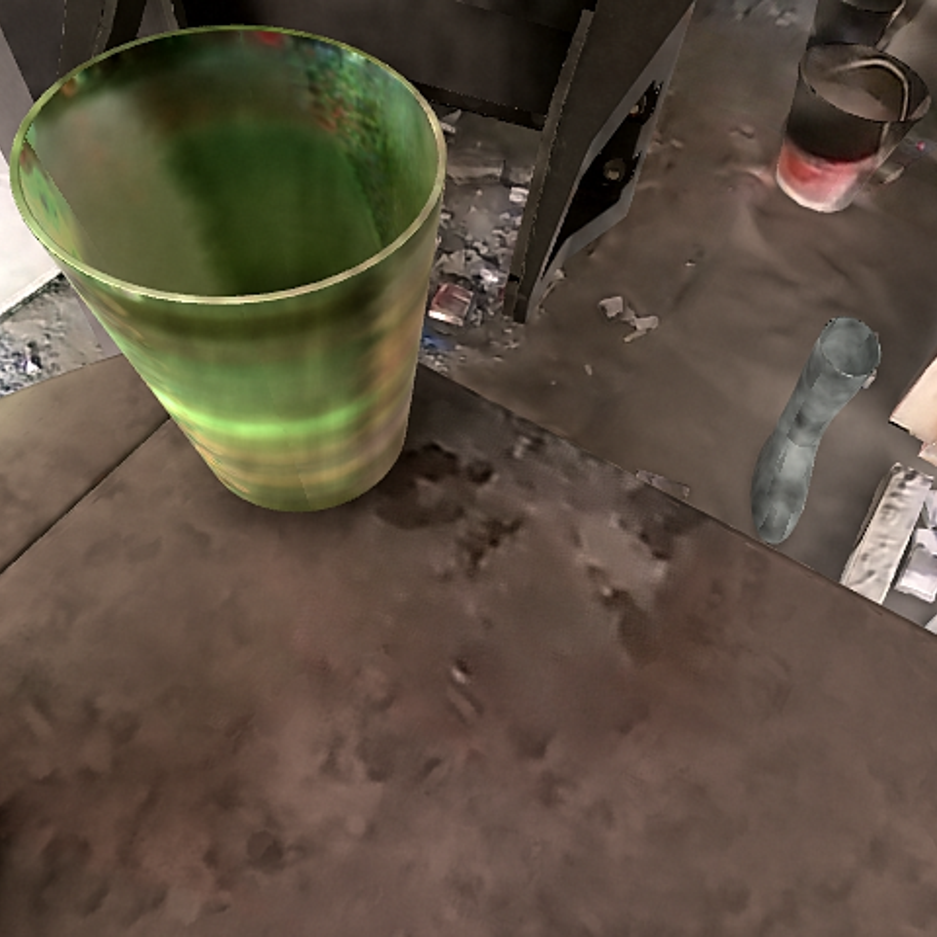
1. In the real world, how wide is the green cup seen at (151, 178)?
A: 4.7cm B: 9.4cm C: 6.6cm
C
2. What's the z-distance of the green cup seen at (151, 178) from the camera?
A: 9.3cm B: 15.8cm C: 5.5cm D: 27.0cm
B
